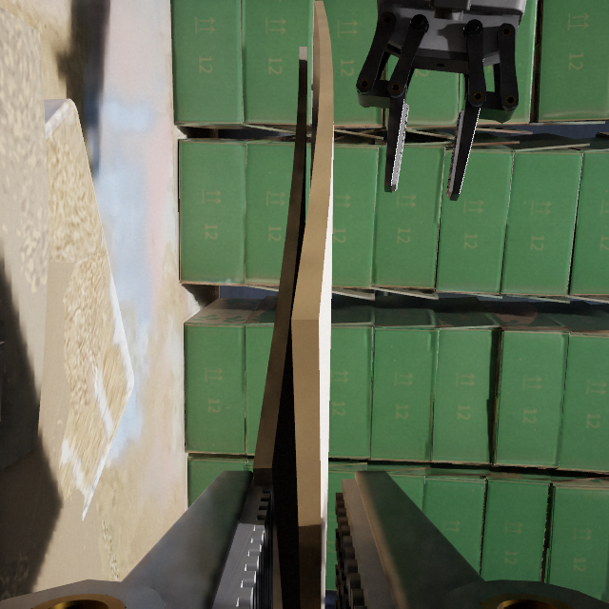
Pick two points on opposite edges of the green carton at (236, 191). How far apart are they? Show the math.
Physical size ≈ 19.6 cm
Edge pixels: (236, 138), (238, 286)
Apparent size = √((238 - 236)² + (286 - 138)²) = 148 px
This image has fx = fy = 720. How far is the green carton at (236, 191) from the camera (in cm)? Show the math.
Depth = focal length × physical size / apparent size = 720 × 19.6 / 148 = 95.4 cm
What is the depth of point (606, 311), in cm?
113.9
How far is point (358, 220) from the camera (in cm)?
95.9
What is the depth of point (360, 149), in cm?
93.1
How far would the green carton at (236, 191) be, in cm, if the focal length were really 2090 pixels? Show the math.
Depth = focal length × physical size / apparent size = 2090 × 19.6 / 148 = 276.8 cm
